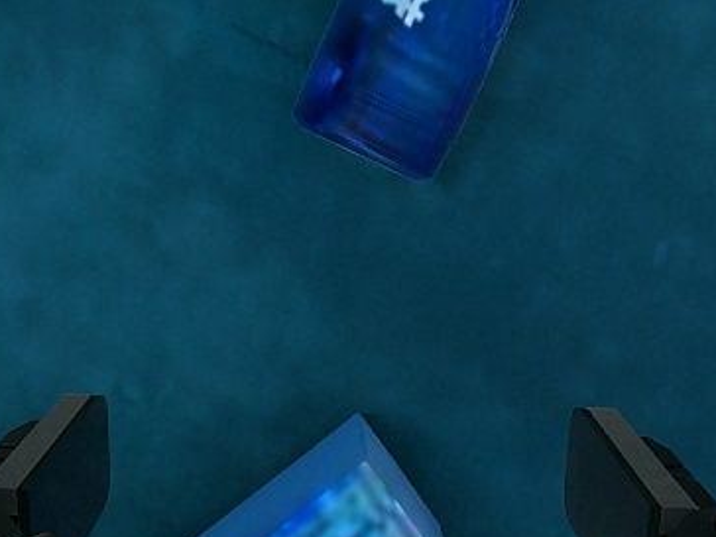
> what is distance of pixel x=349, y=16 to the camera
I need it in millimetres.
230
> Pixel x=510, y=2 or pixel x=89, y=475, farther from camera?
pixel x=510, y=2
> Is pixel x=38, y=469 at a shallower depth than pixel x=577, y=435?
yes
> what is distance of pixel x=416, y=79 to the camera
I need it in millimetres.
223
> How far away from the viewer does pixel x=465, y=28 sit, in millimetres?
223
